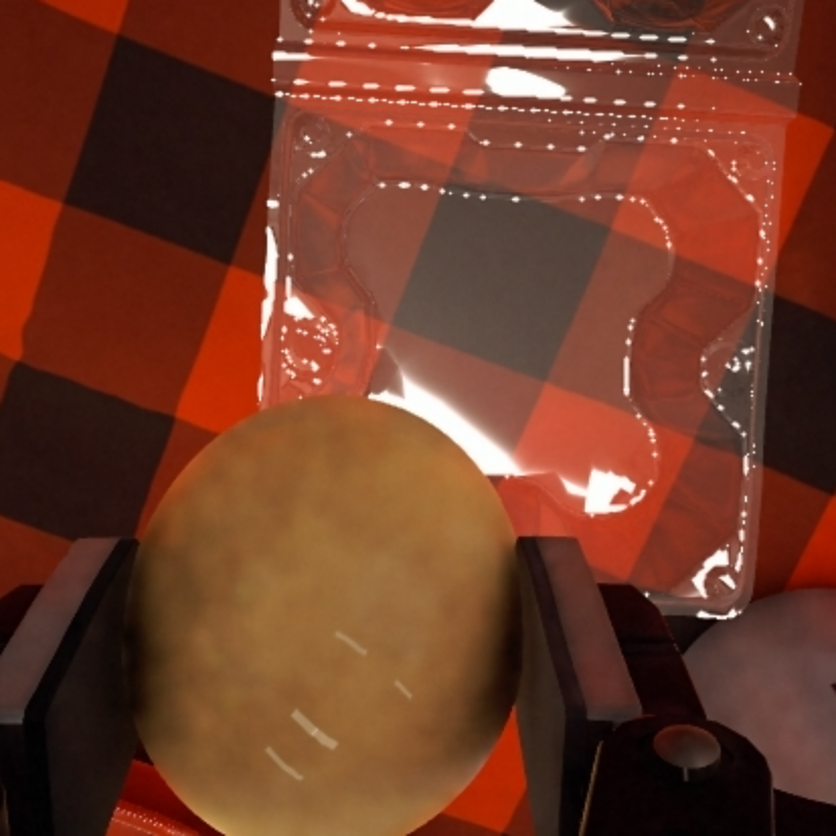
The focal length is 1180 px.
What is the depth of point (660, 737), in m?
0.085
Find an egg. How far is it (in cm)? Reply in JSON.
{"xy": [377, 612], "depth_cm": 10.6}
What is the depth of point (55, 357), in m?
0.285
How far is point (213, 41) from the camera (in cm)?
26.7
